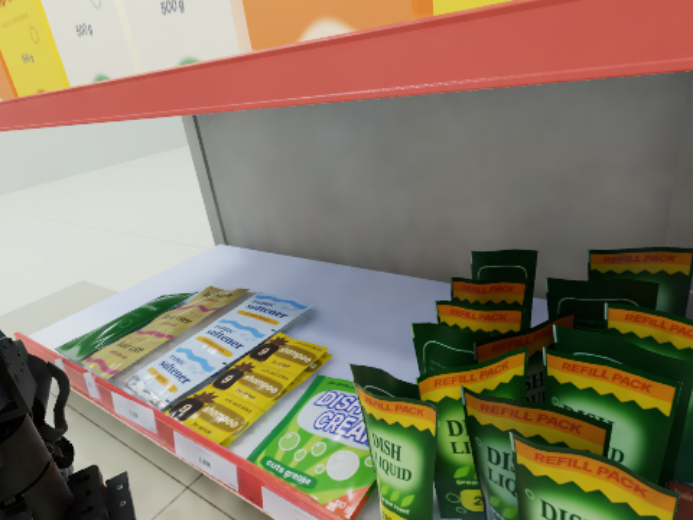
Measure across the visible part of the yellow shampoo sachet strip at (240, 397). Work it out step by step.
True size ≈ 18.8 cm
Opposite edges: (194, 430), (316, 345)
Size in pixels = √((316 - 194)² + (430 - 345)²) = 149 px
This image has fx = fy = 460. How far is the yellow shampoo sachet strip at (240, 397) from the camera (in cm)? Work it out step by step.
Depth = focal length · true size / size in pixels = 460 · 18.8 / 149 = 58.0 cm
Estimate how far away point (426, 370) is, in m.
0.422
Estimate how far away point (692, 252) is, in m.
0.453
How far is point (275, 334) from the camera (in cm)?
68.9
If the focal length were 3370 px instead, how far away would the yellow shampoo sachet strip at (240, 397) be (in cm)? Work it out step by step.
Depth = focal length · true size / size in pixels = 3370 · 18.8 / 149 = 425.2 cm
